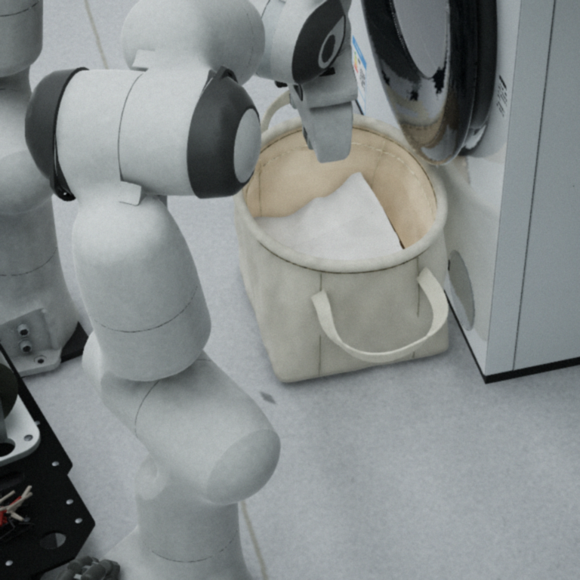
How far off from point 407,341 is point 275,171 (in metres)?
0.294

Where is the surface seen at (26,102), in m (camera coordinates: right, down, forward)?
(-0.308, -0.220, 2.172)

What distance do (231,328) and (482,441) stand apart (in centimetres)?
37.1

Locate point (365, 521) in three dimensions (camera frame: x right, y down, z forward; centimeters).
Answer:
(9.0, 27.6, 220.8)

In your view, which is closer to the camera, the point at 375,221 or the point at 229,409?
the point at 229,409

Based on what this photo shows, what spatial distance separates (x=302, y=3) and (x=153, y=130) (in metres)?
0.427

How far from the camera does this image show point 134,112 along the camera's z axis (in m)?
1.637

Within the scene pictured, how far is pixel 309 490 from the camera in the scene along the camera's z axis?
224.3 centimetres

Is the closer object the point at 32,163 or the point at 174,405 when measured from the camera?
the point at 174,405

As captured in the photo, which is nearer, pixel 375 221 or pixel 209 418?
pixel 209 418

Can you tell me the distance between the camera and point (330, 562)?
7.107ft

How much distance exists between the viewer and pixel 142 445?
2.295 meters

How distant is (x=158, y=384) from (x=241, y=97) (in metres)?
0.338

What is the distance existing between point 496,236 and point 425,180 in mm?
222

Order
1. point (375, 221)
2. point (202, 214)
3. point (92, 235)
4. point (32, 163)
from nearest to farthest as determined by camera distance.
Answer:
point (92, 235) < point (32, 163) < point (375, 221) < point (202, 214)

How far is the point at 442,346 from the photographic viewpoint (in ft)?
7.819

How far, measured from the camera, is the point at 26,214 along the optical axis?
2212mm

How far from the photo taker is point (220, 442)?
70.62 inches

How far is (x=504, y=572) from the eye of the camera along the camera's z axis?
2.153 meters

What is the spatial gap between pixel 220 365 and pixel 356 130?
0.358m

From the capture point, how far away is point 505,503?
7.304ft

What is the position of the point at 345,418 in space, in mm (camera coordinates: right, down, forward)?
(70, 161, 2324)

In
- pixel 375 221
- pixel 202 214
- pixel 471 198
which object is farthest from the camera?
pixel 202 214
